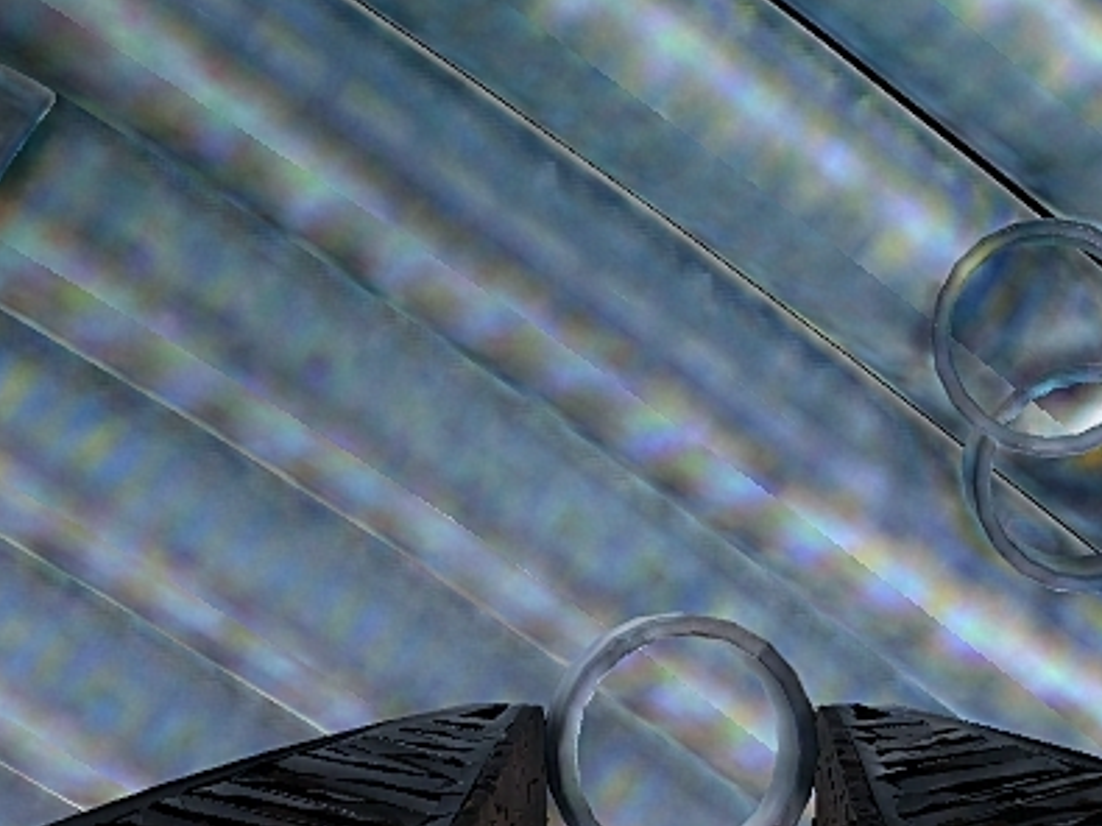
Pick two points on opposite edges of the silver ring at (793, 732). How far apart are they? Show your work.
Actual size ≈ 1.8 cm
Opposite edges: (557, 687), (803, 810)
Size in pixels = √((803 − 557)² + (810 − 687)²) = 275 px
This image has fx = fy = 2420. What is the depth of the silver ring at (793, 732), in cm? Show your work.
Distance = focal length × actual size ÷ size in pixels = 2420 × 1.8 ÷ 275 = 15.8 cm
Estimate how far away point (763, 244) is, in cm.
18.3
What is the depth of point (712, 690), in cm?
19.7
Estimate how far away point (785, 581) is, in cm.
19.8
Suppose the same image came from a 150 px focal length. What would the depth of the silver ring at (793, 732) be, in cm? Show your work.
Distance = focal length × actual size ÷ size in pixels = 150 × 1.8 ÷ 275 = 1.0 cm
